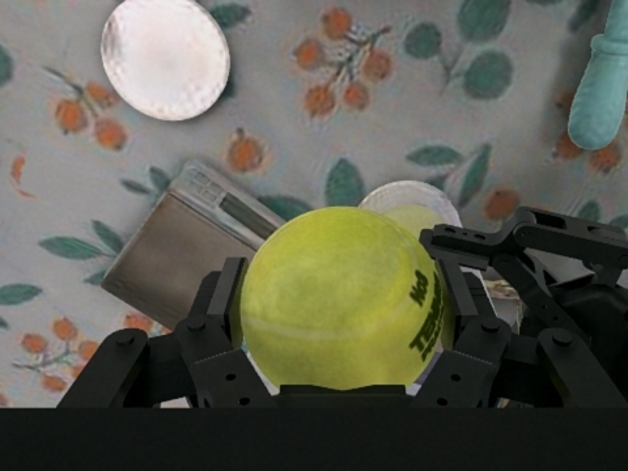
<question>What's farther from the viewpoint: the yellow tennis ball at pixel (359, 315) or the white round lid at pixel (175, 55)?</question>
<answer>white round lid</answer>
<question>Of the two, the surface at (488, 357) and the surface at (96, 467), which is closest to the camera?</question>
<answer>surface at (96, 467)</answer>
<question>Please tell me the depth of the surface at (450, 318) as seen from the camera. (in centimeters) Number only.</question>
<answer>17.3</answer>
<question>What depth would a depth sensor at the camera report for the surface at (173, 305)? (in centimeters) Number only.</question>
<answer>43.1</answer>
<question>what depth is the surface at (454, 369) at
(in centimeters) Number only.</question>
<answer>13.6</answer>
